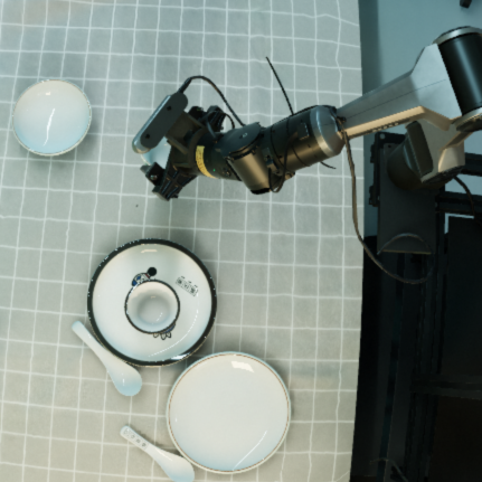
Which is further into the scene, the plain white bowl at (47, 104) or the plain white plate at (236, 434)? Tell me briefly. The plain white bowl.
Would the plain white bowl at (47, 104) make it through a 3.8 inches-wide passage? nope
